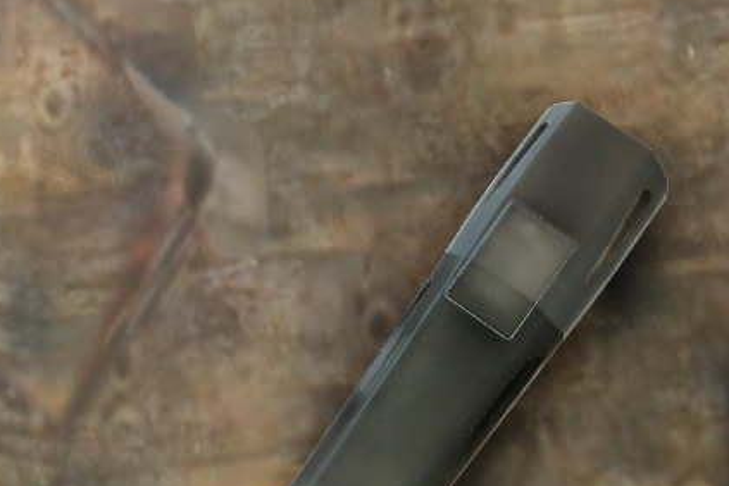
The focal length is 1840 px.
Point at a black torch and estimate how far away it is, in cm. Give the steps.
Position in the image: (454, 345)
Edge pixels: (418, 294), (535, 377)
Apparent size = √((535 - 418)² + (377 - 294)²) = 143 px
Actual size ≈ 3.0 cm
Depth = focal length × actual size / apparent size = 1840 × 3.0 / 143 = 38.6 cm
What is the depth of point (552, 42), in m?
0.415
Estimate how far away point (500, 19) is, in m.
0.417
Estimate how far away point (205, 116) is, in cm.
41.4
